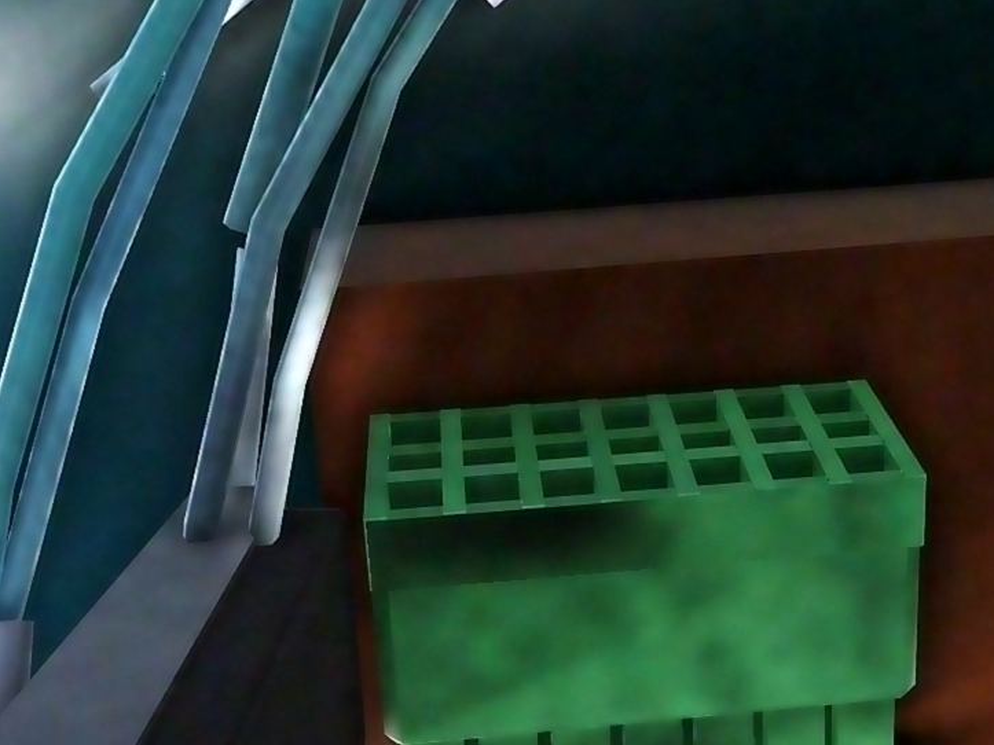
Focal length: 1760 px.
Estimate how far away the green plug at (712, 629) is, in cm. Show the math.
True size ≈ 2.5 cm
Edge pixels: (376, 653), (916, 615)
Size in the image = √((916 − 376)² + (653 − 615)²) = 541 px
Distance = focal length × true size / size in the image = 1760 × 2.5 / 541 = 8.1 cm
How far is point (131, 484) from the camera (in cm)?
10.4
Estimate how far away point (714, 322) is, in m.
0.091
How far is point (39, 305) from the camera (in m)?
0.072
